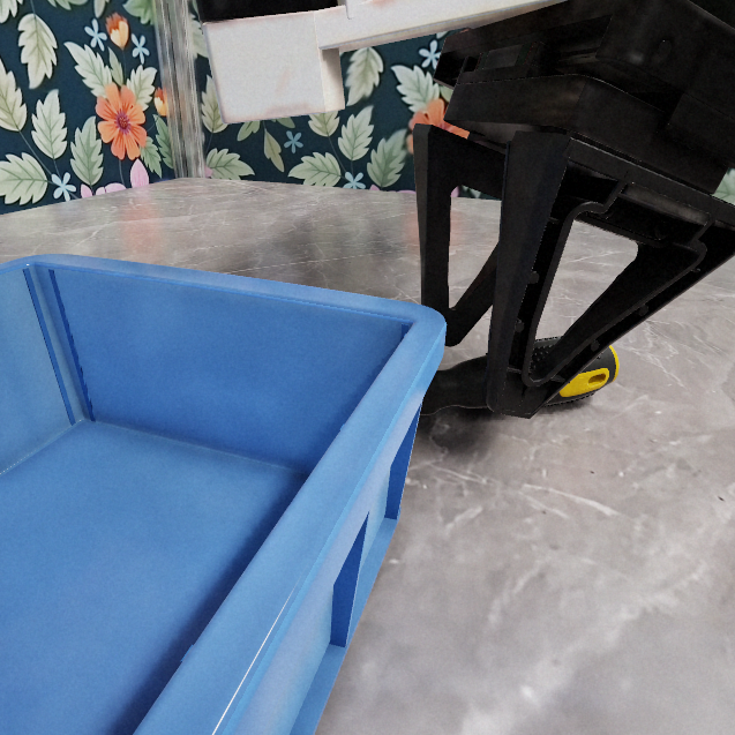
Input: Quick one: depth of the spot at (x=690, y=587)? Use cm.
Output: 13.3
Input: Quick one: depth of the spot at (x=425, y=722)? Use cm.
Output: 10.2
Input: Quick one: depth of the spot at (x=208, y=223)? Use cm.
Output: 47.5
Input: Quick one: depth of the spot at (x=710, y=505)? Use cm.
Output: 16.0
Input: Quick one: depth of the spot at (x=227, y=507)? Use cm.
Output: 14.6
Input: Quick one: depth of the spot at (x=440, y=467)? Use cm.
Output: 17.2
